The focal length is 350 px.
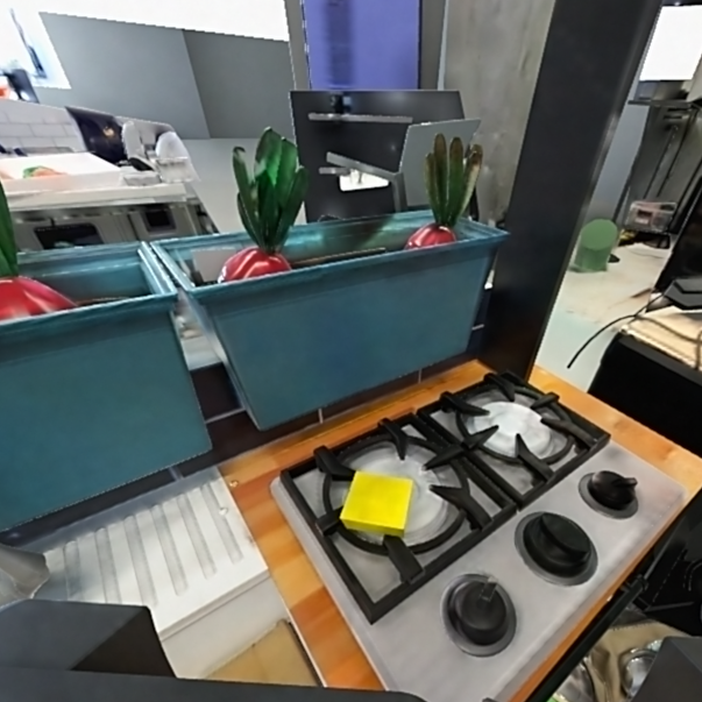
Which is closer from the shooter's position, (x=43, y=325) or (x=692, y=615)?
(x=43, y=325)

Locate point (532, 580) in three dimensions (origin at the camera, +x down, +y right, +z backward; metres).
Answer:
(0.160, 0.126, -0.188)

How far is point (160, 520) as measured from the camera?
0.913 feet

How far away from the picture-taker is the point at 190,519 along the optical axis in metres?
0.28

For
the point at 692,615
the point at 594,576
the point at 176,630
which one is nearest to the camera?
the point at 594,576

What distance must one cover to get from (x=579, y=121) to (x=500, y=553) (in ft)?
1.14

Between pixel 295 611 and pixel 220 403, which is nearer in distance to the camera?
pixel 295 611

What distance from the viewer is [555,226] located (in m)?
0.34

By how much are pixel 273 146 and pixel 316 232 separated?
99 mm

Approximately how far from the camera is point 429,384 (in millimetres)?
416

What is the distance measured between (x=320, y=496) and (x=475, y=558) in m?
0.13

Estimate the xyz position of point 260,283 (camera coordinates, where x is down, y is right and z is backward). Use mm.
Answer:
(-28, -46, -234)

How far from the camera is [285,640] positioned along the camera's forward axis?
254 mm

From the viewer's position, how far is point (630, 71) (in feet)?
0.91

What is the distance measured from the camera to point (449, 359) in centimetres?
43.2

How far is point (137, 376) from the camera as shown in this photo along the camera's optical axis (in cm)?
22.8

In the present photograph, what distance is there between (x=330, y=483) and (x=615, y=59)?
1.226ft
